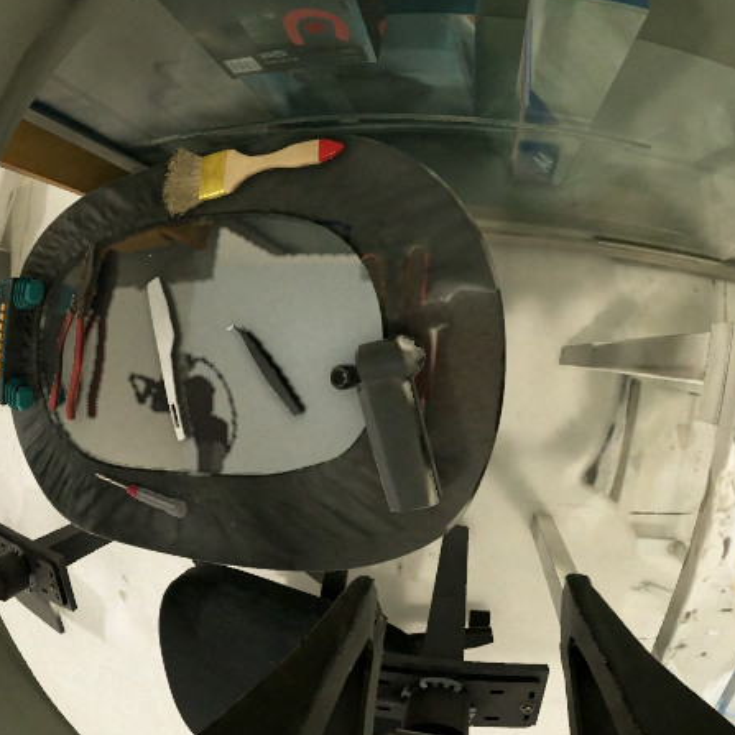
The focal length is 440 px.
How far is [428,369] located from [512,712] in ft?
1.135

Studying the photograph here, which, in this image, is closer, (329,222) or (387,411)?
(387,411)

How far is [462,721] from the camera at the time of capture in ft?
0.932

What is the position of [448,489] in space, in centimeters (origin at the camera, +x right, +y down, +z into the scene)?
(6.5, 10.0, 34.6)

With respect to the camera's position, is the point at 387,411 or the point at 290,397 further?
the point at 290,397

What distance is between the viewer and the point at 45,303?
465 mm

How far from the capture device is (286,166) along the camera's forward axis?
37.2 cm

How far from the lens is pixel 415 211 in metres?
0.348

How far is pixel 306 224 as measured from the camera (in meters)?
0.378

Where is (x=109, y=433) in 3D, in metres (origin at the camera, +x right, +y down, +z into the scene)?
(-0.301, 0.067, 0.443)

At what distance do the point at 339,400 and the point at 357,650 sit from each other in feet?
0.989

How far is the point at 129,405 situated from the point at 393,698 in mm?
399

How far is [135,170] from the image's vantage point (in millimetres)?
496

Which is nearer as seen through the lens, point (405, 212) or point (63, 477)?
point (405, 212)

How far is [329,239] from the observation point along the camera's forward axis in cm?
37.3

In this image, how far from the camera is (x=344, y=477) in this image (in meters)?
0.367

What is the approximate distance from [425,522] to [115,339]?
378mm
